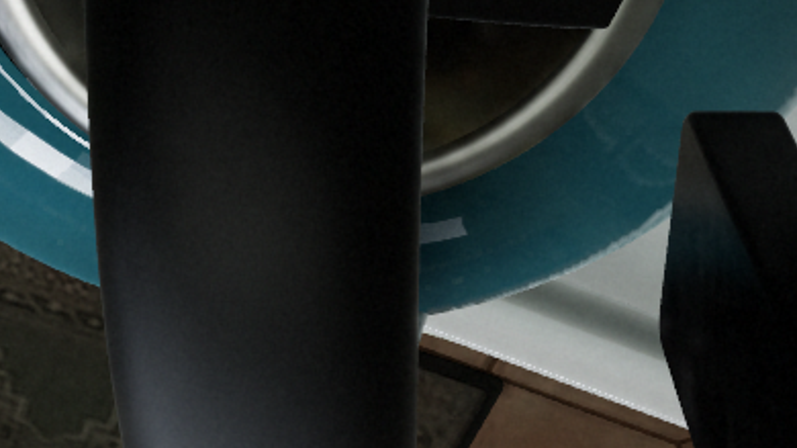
How far away along the pointing direction is the spot at (x=9, y=221) from the gripper fingertips, in mm? Just the number. 85
The spot at (x=9, y=221) — how much sideways and how much up or down to line up, in mm? Just the number. Use signs: + is left and up. [42, -62]
